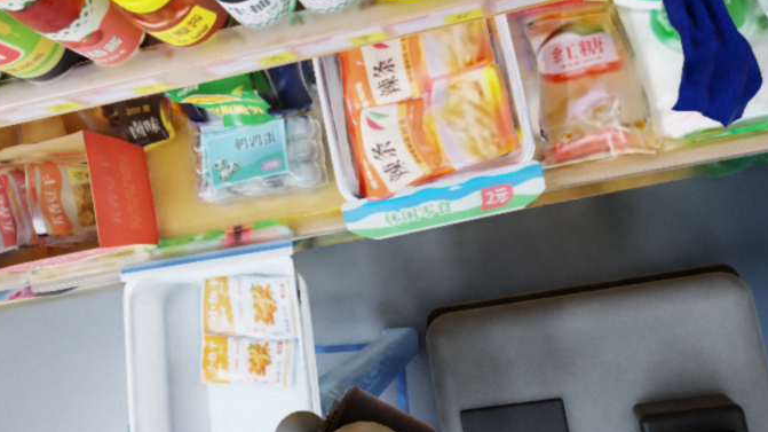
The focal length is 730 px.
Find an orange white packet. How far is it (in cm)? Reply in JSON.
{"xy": [259, 301], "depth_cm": 89.9}
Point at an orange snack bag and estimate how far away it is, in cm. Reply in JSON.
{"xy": [393, 156], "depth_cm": 77.6}
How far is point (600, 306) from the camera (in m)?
1.059
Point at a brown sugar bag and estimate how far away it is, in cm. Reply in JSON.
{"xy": [569, 69], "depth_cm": 80.0}
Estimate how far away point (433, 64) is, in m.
0.784
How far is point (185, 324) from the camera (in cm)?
92.2
